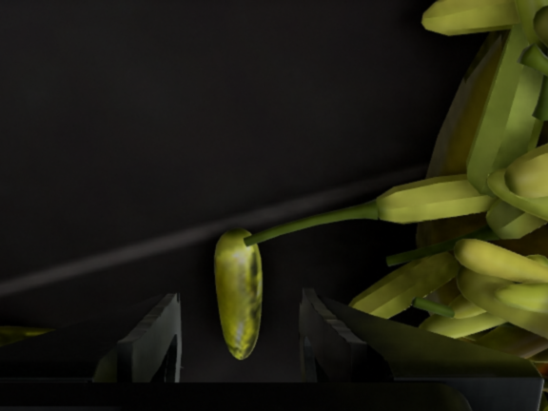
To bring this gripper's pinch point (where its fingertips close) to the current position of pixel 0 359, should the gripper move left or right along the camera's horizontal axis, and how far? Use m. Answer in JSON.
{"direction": "left", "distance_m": 0.030}

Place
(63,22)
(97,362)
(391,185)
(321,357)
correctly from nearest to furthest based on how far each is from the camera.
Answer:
(97,362) → (321,357) → (63,22) → (391,185)

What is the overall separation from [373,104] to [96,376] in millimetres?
98

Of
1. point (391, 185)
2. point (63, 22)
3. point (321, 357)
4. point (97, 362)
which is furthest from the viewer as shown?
point (391, 185)

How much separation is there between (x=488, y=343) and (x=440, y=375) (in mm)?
72

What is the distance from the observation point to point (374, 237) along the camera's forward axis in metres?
0.189

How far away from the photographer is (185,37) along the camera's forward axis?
15.8 centimetres

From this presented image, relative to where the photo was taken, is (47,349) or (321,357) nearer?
(47,349)

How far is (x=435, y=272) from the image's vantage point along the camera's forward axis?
0.183 metres

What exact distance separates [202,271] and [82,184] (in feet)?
0.131

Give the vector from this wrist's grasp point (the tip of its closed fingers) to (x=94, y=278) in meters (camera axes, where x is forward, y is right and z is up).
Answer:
(0.015, -0.040, 0.007)

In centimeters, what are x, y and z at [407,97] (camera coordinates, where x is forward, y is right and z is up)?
(16.8, 3.1, 2.5)

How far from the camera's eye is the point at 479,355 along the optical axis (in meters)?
0.104

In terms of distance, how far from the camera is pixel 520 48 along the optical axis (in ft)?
0.490

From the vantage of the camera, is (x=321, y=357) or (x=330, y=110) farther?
(x=330, y=110)

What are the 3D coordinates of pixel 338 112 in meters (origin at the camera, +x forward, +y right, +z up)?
(0.169, 0.015, 0.022)

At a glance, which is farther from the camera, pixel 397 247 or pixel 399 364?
pixel 397 247

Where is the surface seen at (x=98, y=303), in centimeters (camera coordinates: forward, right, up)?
(19.7, -4.9, -2.7)

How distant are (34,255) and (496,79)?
0.122 meters

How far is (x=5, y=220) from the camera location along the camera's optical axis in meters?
0.181

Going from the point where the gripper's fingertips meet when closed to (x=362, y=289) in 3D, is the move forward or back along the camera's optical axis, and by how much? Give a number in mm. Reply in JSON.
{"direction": "forward", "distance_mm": 21}

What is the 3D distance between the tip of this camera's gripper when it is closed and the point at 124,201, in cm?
4.1

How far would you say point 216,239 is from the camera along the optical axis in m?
0.187

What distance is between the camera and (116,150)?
17.2 cm

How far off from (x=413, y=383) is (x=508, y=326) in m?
0.073

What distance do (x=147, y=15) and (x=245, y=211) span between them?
5.5 cm

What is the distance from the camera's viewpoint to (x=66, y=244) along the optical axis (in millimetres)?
186
